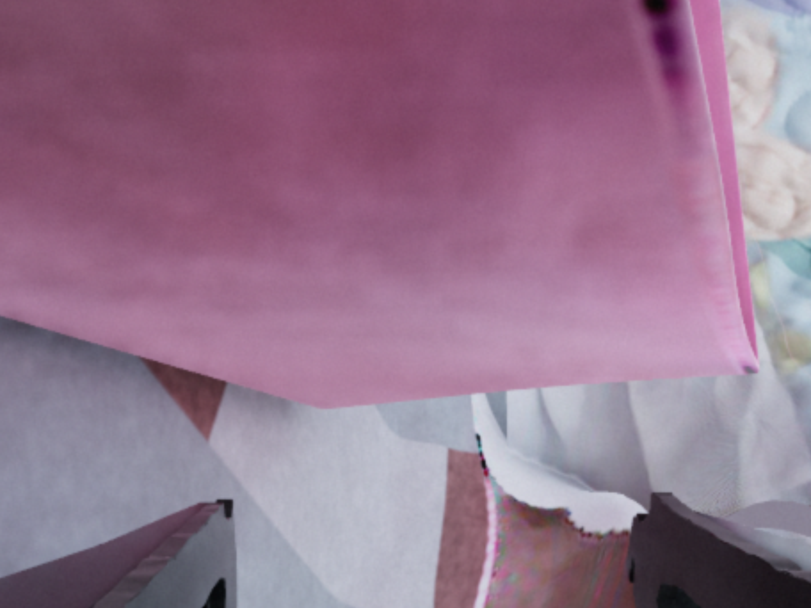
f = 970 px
Q: Is the target, pixel 621,397, left or right of where the fingers are?
A: Easy: right.
Q: Tell me if pixel 788,404 is further right than the fingers. Reply YES or NO.
A: YES
Q: Estimate how far pixel 794,413 sits to the left or right of the gripper tips.
A: My estimate is 12.8 centimetres to the right.
Q: How far does the arm still need to advance before the fingertips are even with pixel 794,413?
A: About 16.6 centimetres.
